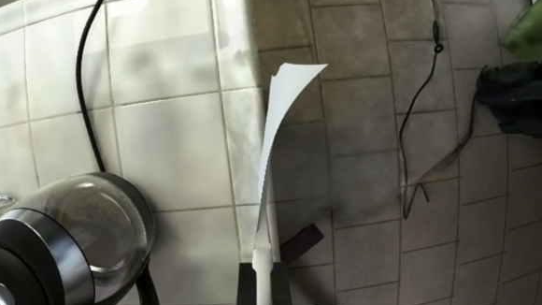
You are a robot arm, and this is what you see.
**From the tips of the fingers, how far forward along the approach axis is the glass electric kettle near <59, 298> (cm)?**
Approx. 8.3 cm.

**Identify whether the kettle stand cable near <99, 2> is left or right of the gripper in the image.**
Going by the photo, left.

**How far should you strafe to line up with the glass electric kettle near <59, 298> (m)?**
0.169 m left, approximately.

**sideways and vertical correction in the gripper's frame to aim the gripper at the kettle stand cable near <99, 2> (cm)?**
It's 20.9 cm left and 17.8 cm up in the gripper's frame.

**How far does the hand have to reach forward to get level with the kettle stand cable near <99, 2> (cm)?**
Approximately 32.4 cm.

